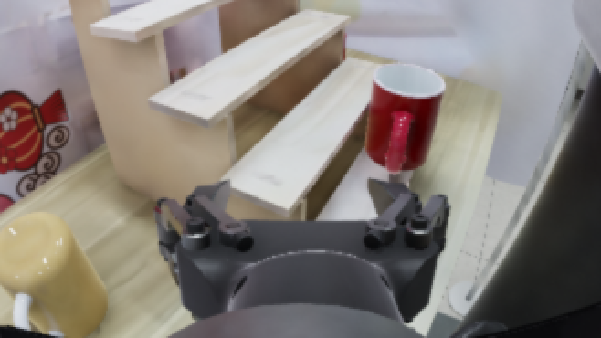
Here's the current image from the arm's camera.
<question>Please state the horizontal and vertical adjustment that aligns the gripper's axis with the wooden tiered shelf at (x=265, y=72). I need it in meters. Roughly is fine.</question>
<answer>left 0.03 m and up 0.07 m</answer>
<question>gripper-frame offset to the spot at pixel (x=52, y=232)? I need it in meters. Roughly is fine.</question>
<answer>left 0.20 m, down 0.05 m and forward 0.01 m</answer>
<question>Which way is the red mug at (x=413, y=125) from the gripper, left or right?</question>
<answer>right</answer>
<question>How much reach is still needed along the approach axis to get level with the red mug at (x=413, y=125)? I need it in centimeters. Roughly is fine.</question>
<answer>14 cm</answer>
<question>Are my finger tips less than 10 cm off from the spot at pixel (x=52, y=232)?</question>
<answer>nope</answer>
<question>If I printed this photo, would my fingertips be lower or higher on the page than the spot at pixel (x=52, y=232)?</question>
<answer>higher</answer>
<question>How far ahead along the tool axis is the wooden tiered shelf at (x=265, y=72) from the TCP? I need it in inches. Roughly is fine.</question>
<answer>5 in</answer>
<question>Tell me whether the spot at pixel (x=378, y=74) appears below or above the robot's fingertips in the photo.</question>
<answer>above</answer>
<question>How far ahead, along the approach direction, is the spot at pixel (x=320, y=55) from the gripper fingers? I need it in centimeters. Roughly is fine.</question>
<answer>29 cm</answer>
